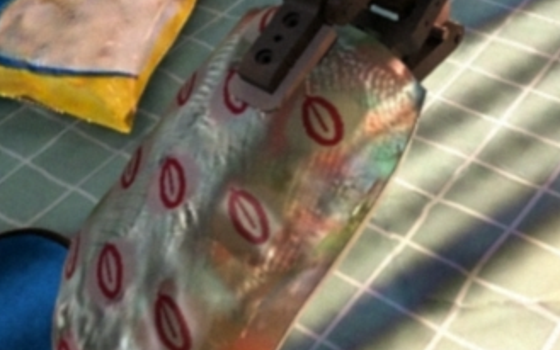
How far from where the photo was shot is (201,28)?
60.4 cm

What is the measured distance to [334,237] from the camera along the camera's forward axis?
0.253 meters

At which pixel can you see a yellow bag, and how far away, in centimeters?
(58, 12), 53.9 centimeters

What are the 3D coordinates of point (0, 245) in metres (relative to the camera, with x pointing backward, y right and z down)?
(-0.457, -0.158, 0.040)

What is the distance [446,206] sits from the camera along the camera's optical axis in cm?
45.8

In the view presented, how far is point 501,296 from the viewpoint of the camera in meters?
0.410

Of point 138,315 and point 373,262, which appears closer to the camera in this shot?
point 138,315

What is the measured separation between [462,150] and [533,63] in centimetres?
10.2

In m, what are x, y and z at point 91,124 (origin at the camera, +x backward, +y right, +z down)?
(-0.537, -0.127, -0.034)

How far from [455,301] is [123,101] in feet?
0.806

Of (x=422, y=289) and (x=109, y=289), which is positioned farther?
(x=422, y=289)

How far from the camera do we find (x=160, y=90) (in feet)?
1.823

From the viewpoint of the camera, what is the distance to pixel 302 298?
255mm

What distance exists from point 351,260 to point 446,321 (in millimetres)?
63

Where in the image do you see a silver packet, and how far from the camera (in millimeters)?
[271,192], 253 millimeters

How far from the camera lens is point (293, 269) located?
24.9cm

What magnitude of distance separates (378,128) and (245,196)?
49 millimetres

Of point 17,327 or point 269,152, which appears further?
point 17,327

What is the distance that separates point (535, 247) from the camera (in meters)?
0.431
